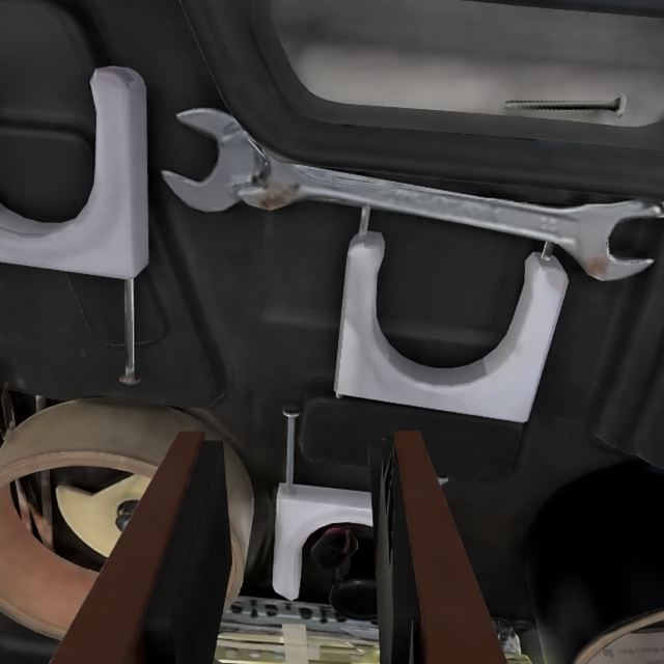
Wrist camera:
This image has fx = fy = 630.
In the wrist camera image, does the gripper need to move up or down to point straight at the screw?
up
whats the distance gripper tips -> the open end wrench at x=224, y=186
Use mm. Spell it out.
ninety-six millimetres
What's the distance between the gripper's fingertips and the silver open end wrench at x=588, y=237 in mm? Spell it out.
one hundred six millimetres
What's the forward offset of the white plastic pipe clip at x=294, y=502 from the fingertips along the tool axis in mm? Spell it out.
eighty-seven millimetres
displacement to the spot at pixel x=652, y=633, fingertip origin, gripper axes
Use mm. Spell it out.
right one hundred twenty-five millimetres, down one hundred thirty millimetres, forward eighty-seven millimetres
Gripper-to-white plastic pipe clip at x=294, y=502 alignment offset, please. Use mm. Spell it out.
left seven millimetres, down seventy millimetres
